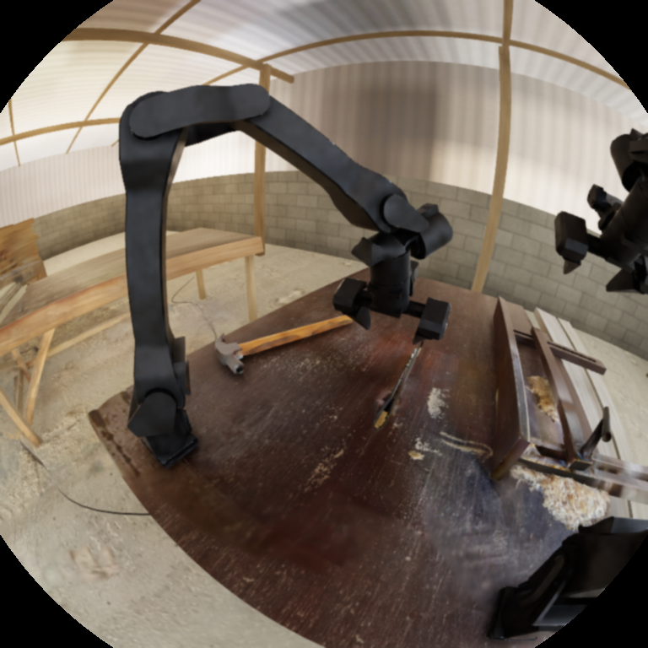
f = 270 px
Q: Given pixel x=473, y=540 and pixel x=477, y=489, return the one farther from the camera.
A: pixel x=477, y=489
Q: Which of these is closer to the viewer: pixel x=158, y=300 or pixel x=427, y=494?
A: pixel x=158, y=300
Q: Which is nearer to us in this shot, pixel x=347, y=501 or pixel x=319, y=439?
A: pixel x=347, y=501
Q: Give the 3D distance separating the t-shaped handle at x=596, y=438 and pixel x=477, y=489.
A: 0.212m
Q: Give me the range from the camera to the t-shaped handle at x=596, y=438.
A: 0.221m
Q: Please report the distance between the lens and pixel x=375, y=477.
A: 0.300m
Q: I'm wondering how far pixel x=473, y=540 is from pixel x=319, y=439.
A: 0.254m
